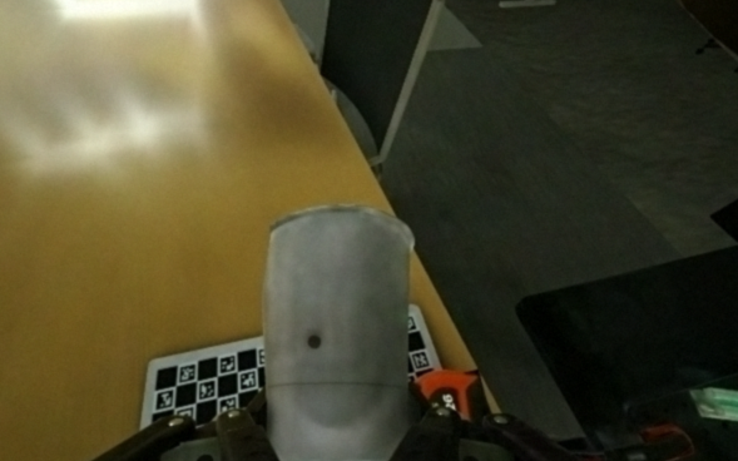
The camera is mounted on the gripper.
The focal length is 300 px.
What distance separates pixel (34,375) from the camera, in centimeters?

27.7 cm

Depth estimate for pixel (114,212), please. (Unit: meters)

0.399 m

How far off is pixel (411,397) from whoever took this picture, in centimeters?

13.4 cm

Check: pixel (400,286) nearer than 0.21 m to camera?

Yes

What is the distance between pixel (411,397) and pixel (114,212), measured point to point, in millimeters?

477 mm

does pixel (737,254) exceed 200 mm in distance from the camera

Yes

